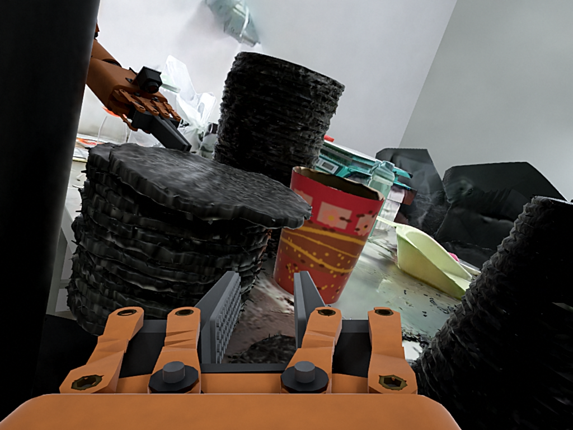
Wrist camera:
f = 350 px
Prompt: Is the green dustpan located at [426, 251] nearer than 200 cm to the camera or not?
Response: Yes

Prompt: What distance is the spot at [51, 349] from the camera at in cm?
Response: 64.7 cm

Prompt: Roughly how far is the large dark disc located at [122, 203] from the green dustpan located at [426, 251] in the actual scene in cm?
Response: 89.9 cm

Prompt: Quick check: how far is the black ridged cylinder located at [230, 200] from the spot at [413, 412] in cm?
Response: 24.3 cm

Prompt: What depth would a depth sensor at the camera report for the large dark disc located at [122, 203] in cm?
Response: 31.2 cm

